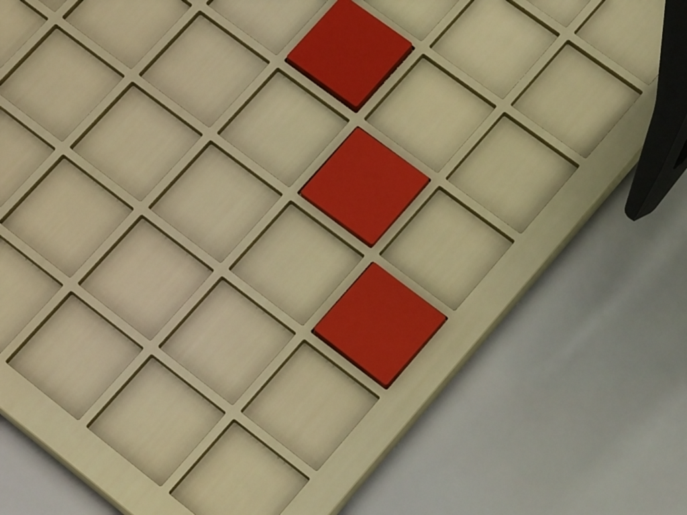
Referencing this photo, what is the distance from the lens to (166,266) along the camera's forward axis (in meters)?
0.671

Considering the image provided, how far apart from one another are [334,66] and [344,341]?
8.4cm

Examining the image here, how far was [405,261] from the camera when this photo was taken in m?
0.670

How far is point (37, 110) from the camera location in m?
0.691

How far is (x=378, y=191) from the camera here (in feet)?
2.211

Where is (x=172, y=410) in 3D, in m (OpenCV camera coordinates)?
(-0.046, 0.041, 0.655)

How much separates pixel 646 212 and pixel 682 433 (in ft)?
0.310

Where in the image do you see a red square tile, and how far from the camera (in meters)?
(385, 311), 0.660 meters

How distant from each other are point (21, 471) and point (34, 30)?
13.1 cm

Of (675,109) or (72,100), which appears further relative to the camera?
(72,100)

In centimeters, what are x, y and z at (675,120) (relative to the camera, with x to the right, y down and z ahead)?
(7.6, -3.1, 55.5)

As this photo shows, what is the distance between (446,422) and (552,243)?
0.190ft

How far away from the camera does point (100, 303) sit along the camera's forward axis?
2.182 feet

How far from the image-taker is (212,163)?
2.242ft

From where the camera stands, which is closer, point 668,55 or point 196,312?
point 668,55

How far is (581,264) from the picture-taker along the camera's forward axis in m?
0.675

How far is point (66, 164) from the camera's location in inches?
26.93

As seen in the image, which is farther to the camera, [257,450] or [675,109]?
[257,450]
